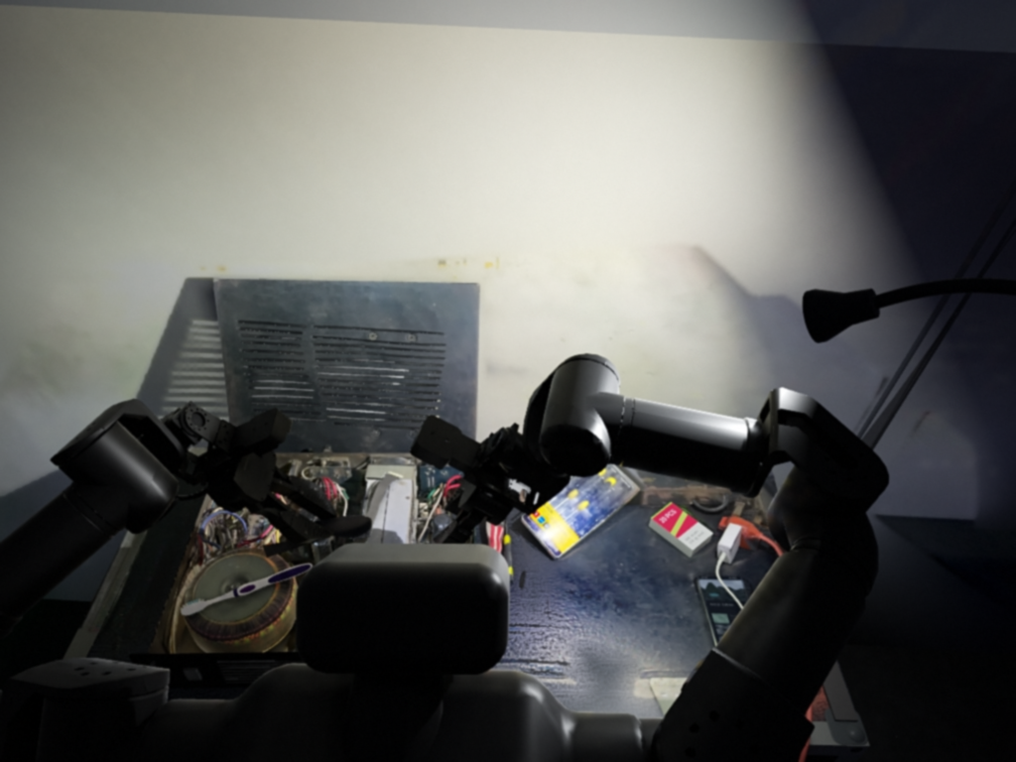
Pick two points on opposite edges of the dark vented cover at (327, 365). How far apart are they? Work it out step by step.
Physical size ≈ 45.5 cm
Edge pixels: (223, 364), (478, 368)
Size in the image = √((478 - 223)² + (368 - 364)²) = 255 px
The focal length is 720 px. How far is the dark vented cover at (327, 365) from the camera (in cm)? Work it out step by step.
Depth = focal length · physical size / size in the image = 720 · 45.5 / 255 = 128.5 cm
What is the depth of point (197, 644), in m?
1.060
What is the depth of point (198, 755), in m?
0.527
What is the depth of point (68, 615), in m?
1.941
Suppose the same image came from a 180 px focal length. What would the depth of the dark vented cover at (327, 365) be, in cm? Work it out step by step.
Depth = focal length · physical size / size in the image = 180 · 45.5 / 255 = 32.1 cm
